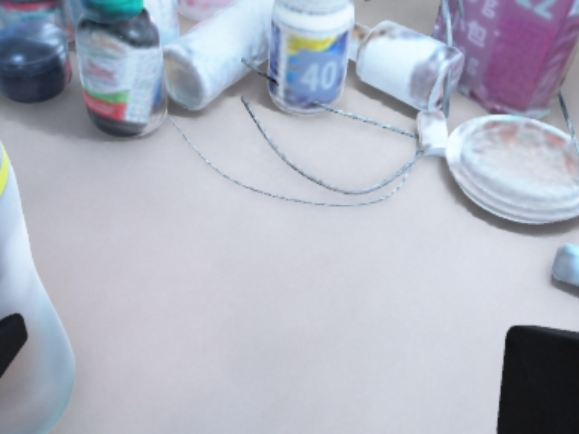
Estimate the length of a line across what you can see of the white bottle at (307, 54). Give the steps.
Physical size: about 5.8 cm
Opposite edges: (269, 52), (348, 57)
Apparent size = sqrt((348 - 269)^2 + (57 - 52)^2) = 79 px
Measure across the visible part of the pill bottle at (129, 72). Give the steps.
Physical size: about 5.8 cm
Opposite edges: (81, 78), (164, 68)
Apparent size = sqrt((164 - 81)^2 + (78 - 68)^2) = 84 px
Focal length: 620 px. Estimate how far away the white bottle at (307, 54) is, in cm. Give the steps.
Depth = focal length * physical size / apparent size = 620 * 5.8 / 79 = 45.5 cm
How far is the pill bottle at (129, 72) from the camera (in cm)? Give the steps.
Depth = focal length * physical size / apparent size = 620 * 5.8 / 84 = 42.8 cm
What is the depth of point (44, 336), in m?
0.26
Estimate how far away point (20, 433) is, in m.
0.27
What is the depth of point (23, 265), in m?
0.23
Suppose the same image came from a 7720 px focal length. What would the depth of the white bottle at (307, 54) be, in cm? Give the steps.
Depth = focal length * physical size / apparent size = 7720 * 5.8 / 79 = 566.8 cm
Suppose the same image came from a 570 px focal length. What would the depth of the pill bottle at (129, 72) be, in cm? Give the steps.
Depth = focal length * physical size / apparent size = 570 * 5.8 / 84 = 39.4 cm
